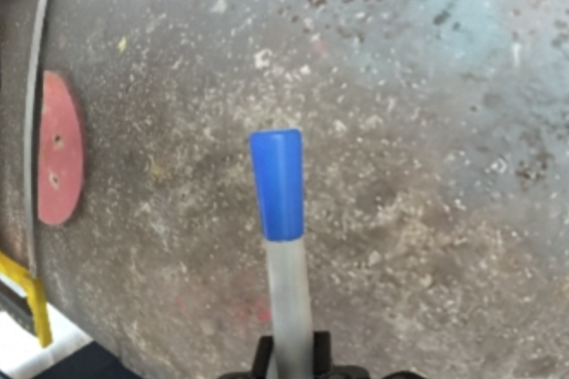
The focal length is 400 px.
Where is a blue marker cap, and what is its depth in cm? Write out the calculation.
Position in the image: (275, 205)
Edge pixels: (274, 129), (282, 241)
Size in the image = √((282 − 274)² + (241 − 129)²) = 112 px
Physical size ≈ 3.7 cm
Distance from the camera = focal length × physical size ÷ size in the image = 400 × 3.7 ÷ 112 = 13.2 cm
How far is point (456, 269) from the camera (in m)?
0.20
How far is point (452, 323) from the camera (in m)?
0.20
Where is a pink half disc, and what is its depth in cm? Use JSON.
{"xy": [71, 161], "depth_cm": 29.1}
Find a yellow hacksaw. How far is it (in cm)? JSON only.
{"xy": [35, 323], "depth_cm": 38.3}
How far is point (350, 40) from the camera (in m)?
0.19
